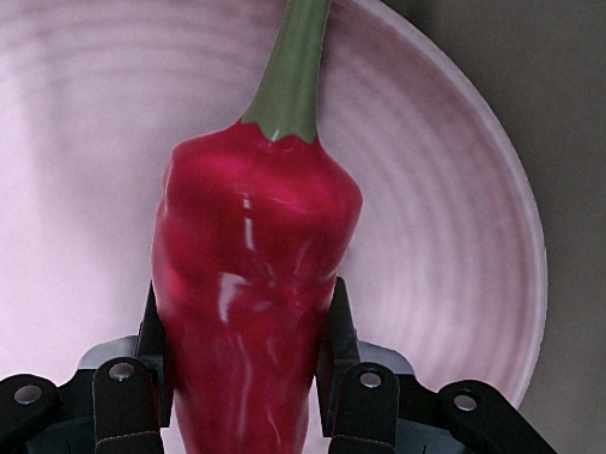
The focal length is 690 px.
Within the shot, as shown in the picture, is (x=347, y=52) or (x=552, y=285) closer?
(x=347, y=52)

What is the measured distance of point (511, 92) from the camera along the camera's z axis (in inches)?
7.00

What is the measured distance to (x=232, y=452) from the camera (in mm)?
165

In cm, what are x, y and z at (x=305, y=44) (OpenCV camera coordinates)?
(0.0, -3.4, 13.0)

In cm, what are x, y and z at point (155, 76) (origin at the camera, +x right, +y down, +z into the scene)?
(-3.5, -3.6, 16.5)

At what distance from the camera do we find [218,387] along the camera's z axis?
0.154m

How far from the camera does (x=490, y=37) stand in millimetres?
171

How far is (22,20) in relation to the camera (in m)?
0.151

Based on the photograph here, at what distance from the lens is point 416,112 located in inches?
6.42

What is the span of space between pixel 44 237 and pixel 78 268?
1.3 cm

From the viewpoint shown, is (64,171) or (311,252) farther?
(64,171)

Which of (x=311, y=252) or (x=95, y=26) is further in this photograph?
(x=95, y=26)

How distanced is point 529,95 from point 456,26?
2.7 centimetres

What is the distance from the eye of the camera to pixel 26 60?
0.159m

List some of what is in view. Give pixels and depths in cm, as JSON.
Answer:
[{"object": "red chili pepper", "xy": [242, 272], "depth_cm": 13.5}]

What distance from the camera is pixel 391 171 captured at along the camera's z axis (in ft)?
0.583

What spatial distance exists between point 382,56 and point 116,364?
87mm

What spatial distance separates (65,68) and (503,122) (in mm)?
110
